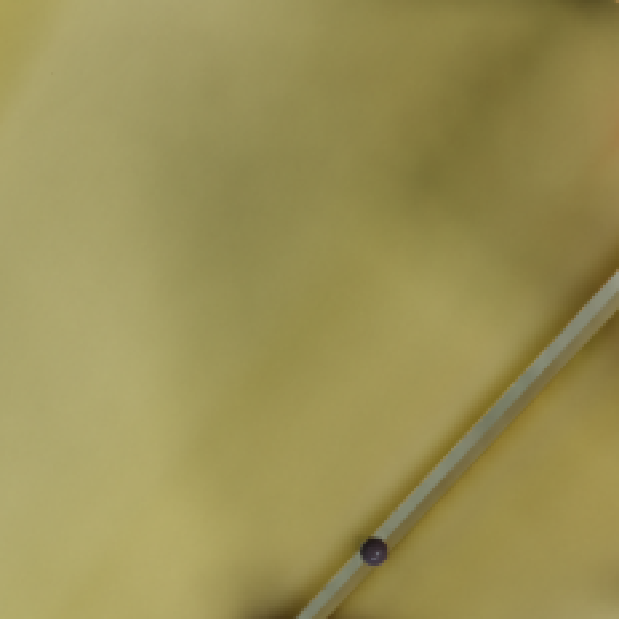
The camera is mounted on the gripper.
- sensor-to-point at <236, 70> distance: 0.16 metres
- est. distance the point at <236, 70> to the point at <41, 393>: 0.08 metres
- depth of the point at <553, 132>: 0.14 metres
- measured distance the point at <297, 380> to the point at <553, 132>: 0.06 metres
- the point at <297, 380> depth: 0.16 metres
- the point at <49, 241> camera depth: 0.17 metres
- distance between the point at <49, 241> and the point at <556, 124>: 0.10 metres
